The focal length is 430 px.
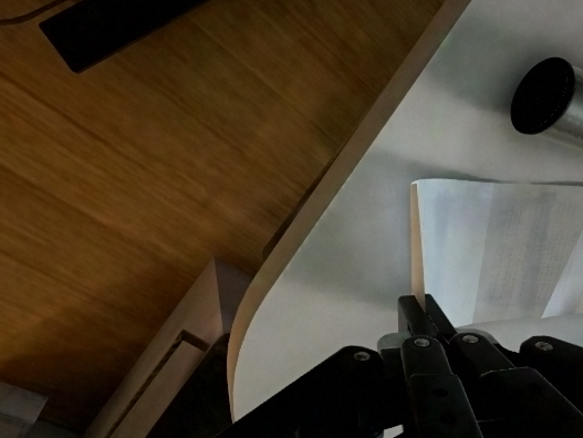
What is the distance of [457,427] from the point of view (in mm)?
76

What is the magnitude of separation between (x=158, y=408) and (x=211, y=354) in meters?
0.22

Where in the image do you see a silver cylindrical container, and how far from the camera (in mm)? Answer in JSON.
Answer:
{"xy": [579, 115], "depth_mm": 177}

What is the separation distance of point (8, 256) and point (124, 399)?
33.8 cm

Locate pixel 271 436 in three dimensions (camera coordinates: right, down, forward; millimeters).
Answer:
(-4, 45, 85)

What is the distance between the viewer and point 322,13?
0.87m

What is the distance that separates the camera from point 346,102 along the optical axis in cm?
91.5

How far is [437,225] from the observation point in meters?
0.20

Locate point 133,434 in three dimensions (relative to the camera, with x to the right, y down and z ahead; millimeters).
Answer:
(-228, 315, 624)

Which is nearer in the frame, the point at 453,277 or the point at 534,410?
the point at 534,410

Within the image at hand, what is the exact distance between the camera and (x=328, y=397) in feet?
0.32

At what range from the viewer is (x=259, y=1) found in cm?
84.5

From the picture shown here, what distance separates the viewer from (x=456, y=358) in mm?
111

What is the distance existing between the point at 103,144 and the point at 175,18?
0.27 m

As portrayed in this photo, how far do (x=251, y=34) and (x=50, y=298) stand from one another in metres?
0.64

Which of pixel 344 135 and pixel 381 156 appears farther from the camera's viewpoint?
pixel 344 135

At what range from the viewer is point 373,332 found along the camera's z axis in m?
0.21

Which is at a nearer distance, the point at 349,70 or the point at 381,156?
the point at 381,156
